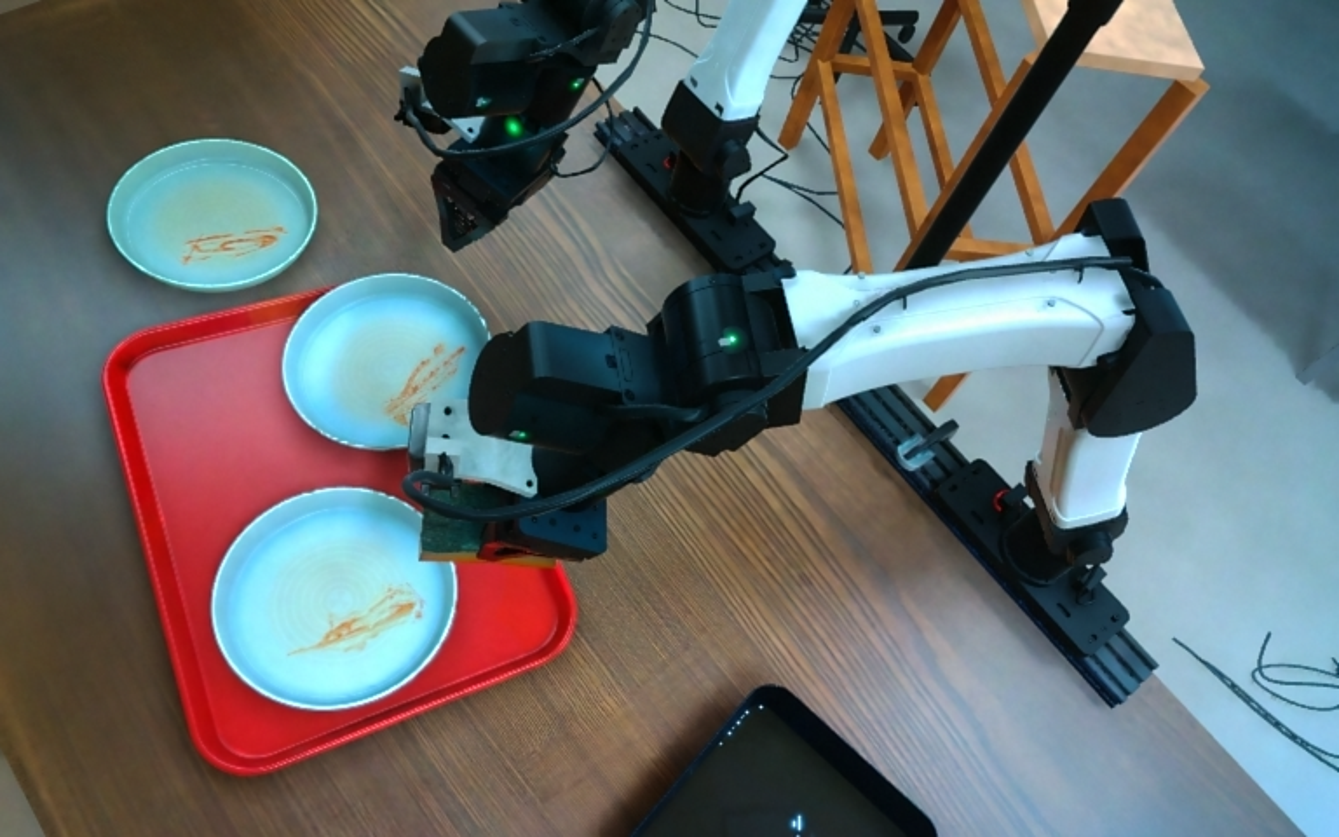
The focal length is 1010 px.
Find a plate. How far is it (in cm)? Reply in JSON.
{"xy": [302, 640], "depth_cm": 78.9}
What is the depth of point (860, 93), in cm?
244.0
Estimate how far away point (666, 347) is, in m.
0.570
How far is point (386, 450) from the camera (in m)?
0.890
